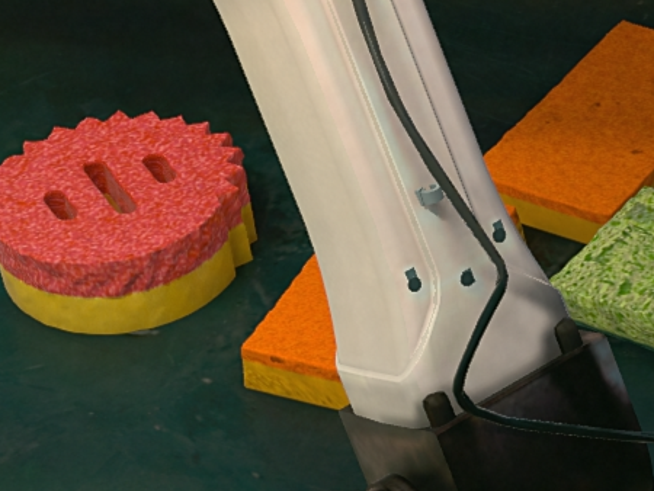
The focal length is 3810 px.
Camera-to-surface at x=204, y=230 range? No need to be exact.
1.5 meters
farther from camera: the surface at x=470, y=387 than the orange cleaning sponge @ x=618, y=144?
Nope
From this vantage point, how far off is the round sponge @ x=141, y=227? No need to be exact.
1.5 meters
What's the range from the camera to the surface at x=475, y=483? No need to be exact.
1.2 meters
So how far is the orange cleaning sponge @ x=618, y=144 from the round sponge @ x=141, y=227? No need to be exact.
0.2 meters
What's the camera's distance to the surface at x=596, y=106? No need to be exact.
1.5 meters
